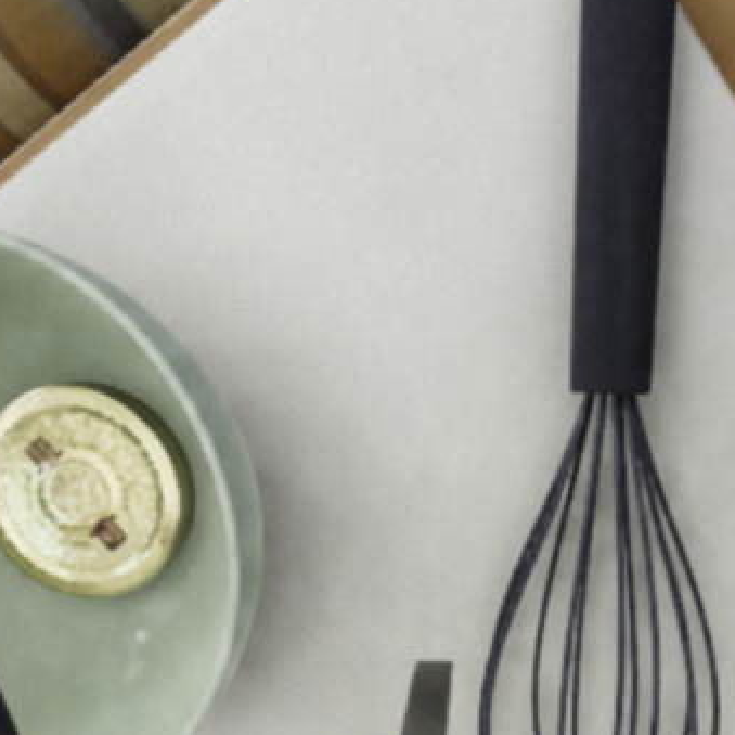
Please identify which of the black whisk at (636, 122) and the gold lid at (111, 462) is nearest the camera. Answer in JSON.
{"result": "black whisk"}
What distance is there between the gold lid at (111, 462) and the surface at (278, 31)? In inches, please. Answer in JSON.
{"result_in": 5}
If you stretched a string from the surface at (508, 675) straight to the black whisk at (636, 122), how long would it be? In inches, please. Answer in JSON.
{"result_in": 6}
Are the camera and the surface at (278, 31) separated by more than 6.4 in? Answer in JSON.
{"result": true}
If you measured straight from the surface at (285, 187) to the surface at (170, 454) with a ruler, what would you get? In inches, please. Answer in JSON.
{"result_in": 3}
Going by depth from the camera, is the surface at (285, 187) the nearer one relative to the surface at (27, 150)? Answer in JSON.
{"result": true}
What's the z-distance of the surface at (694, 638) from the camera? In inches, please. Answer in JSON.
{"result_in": 9}
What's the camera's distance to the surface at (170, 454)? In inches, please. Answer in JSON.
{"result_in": 10}
